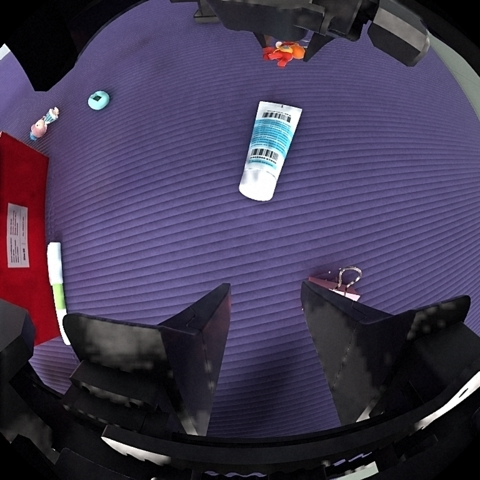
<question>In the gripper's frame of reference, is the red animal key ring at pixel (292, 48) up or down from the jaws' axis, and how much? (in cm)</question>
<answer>18.8 centimetres up</answer>
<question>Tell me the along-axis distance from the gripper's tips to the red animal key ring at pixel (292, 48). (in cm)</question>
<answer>approx. 7.8 centimetres</answer>
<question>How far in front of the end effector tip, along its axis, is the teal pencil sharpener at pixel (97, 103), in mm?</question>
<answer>approx. 147 millimetres</answer>
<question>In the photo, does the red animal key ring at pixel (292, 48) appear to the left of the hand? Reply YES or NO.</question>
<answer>NO</answer>
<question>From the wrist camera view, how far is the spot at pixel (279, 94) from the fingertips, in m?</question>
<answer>approx. 0.237 metres</answer>
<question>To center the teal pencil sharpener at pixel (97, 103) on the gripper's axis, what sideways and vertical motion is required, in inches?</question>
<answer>8.6 inches left / 7.3 inches up</answer>
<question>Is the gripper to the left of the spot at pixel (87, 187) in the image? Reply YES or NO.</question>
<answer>NO</answer>
